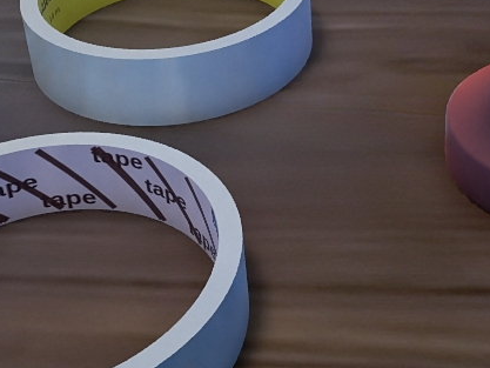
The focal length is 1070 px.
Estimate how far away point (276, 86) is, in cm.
34.3
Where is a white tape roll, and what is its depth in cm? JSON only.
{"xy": [169, 82], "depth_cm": 32.2}
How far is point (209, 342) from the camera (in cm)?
23.2
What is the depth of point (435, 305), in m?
0.26
